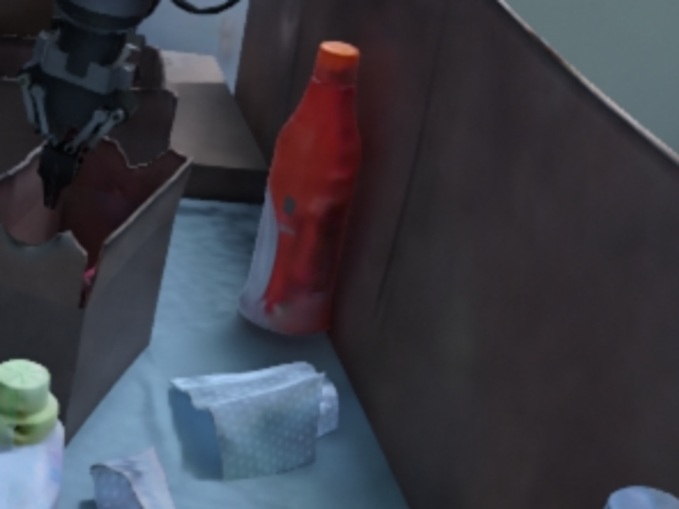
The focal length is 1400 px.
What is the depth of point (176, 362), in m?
1.309
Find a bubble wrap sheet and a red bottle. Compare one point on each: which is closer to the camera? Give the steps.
Bubble wrap sheet: pixel (272, 408), depth ≈ 116.8 cm
Red bottle: pixel (295, 284), depth ≈ 137.2 cm
Comparison: 116.8 < 137.2
Closer: bubble wrap sheet
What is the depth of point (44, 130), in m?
1.100
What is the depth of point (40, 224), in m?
1.258
